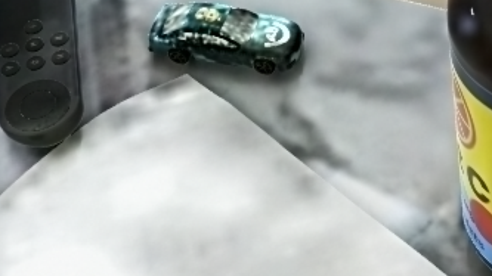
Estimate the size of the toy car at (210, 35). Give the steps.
True span ≈ 7.2 cm
Edges: (150, 28), (304, 47)
Span in pixels = sqrt((304 - 150)^2 + (47 - 28)^2) = 155 px
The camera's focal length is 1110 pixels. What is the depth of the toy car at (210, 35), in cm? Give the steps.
Depth = focal length * true span / span in pixels = 1110 * 7.2 / 155 = 51.6 cm
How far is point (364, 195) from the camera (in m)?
0.46
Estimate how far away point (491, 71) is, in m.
0.33
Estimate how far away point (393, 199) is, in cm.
46.1
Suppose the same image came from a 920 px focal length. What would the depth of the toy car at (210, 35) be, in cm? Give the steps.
Depth = focal length * true span / span in pixels = 920 * 7.2 / 155 = 42.7 cm
